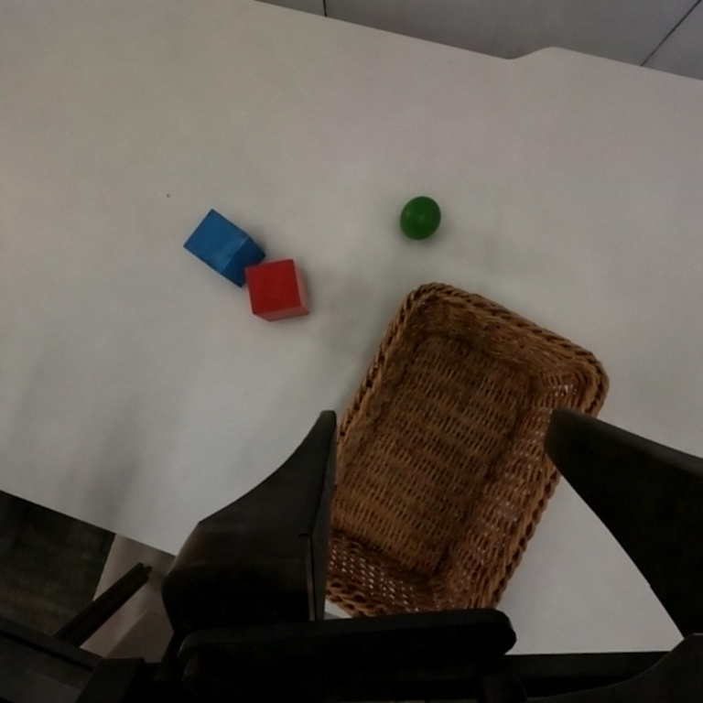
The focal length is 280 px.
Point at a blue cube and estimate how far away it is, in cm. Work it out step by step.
Location: (234, 244)
Opposite edges: (211, 268), (240, 228)
Size in the image = sqrt((240 - 211)^2 + (268 - 228)^2) = 49 px
Real size: about 4.9 cm
Distance = focal length * real size / size in the image = 280 * 4.9 / 49 = 28.0 cm
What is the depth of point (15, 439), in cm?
32.9
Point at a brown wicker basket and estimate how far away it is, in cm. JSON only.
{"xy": [452, 308], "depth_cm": 26.4}
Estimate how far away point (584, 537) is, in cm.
29.6
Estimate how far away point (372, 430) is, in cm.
29.7
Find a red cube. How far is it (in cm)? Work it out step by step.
Location: (277, 292)
Opposite edges: (271, 262), (282, 319)
Size in the image = sqrt((282 - 271)^2 + (319 - 262)^2) = 58 px
Real size: about 6.1 cm
Distance = focal length * real size / size in the image = 280 * 6.1 / 58 = 29.4 cm
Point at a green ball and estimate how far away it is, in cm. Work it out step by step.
Location: (414, 219)
Opposite edges: (406, 204), (434, 232)
Size in the image = sqrt((434 - 406)^2 + (232 - 204)^2) = 40 px
Real size: about 4.2 cm
Distance = focal length * real size / size in the image = 280 * 4.2 / 40 = 29.4 cm
